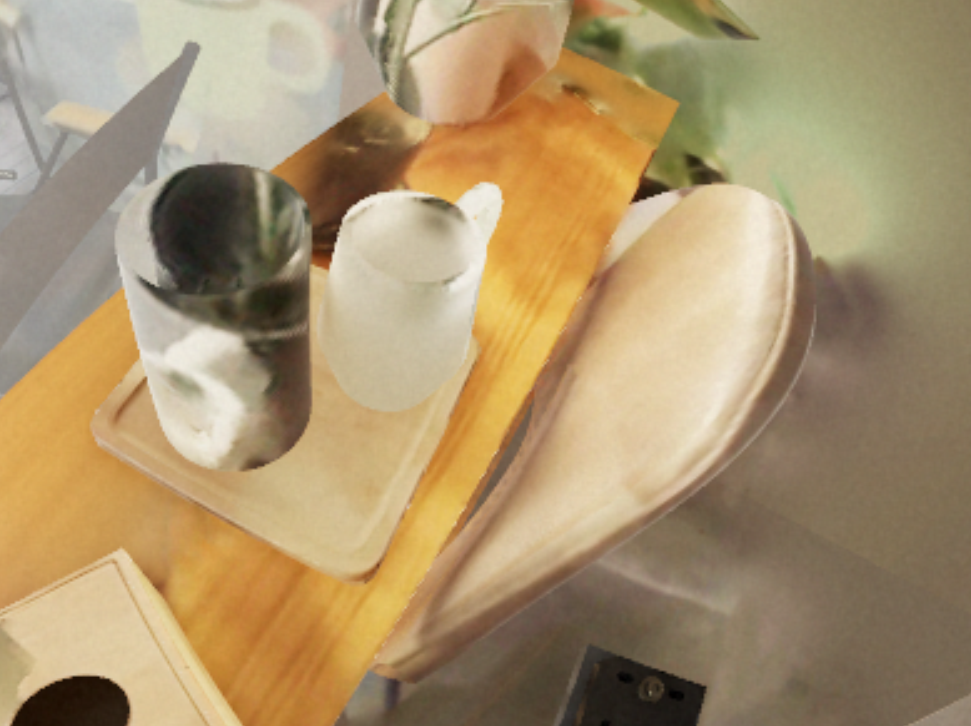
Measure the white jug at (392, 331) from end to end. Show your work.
Actual size ≈ 13.4 cm
Edges: (374, 408), (425, 194)
Size in the image = √((425 − 374)² + (408 − 194)²) = 220 px
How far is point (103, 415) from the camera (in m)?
0.342
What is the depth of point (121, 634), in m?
0.207
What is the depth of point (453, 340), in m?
0.351
